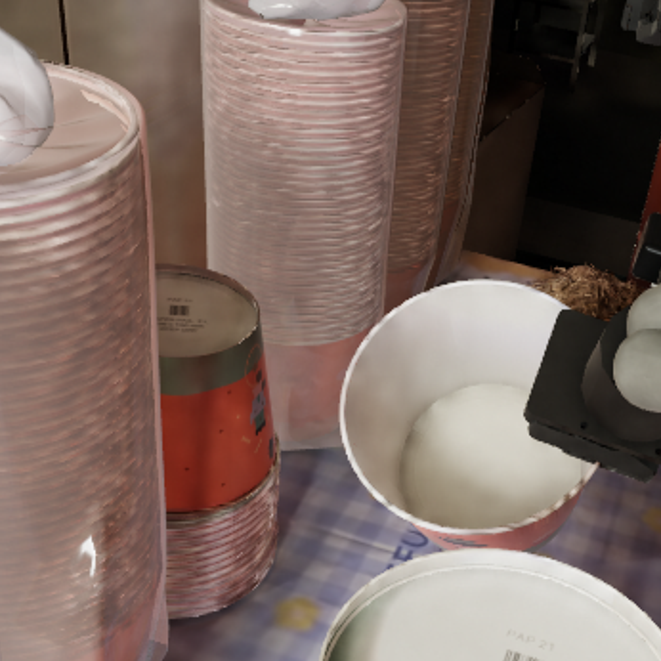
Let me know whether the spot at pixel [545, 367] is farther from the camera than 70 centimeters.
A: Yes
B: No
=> B: No
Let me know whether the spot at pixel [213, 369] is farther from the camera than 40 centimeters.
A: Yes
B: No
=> A: Yes
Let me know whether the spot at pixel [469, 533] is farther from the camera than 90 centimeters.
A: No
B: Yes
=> A: No
